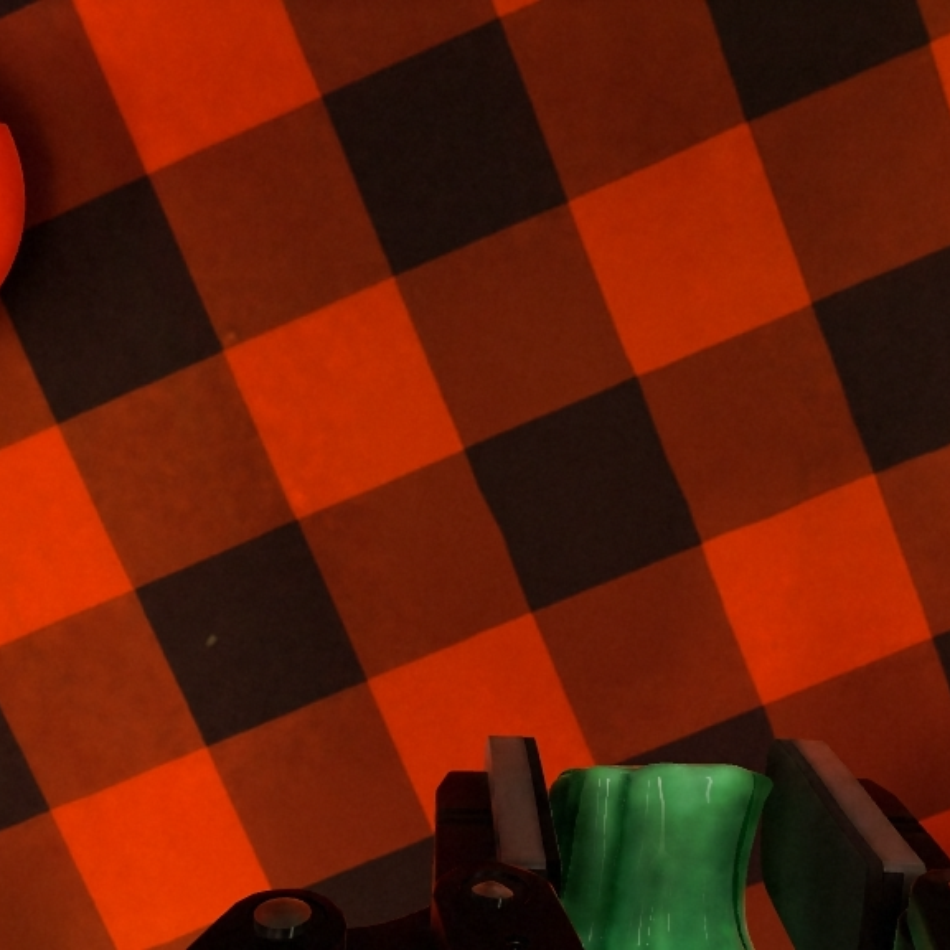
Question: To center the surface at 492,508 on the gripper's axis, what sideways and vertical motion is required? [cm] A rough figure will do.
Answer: Left: 2 centimetres; up: 2 centimetres.

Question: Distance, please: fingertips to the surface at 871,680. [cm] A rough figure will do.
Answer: About 12 centimetres.

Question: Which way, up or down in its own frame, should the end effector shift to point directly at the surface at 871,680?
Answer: Down.

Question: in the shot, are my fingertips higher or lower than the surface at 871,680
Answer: Lower.

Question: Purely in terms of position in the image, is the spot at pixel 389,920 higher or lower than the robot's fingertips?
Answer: Lower.

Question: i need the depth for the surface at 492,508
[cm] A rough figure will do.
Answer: About 26 centimetres.

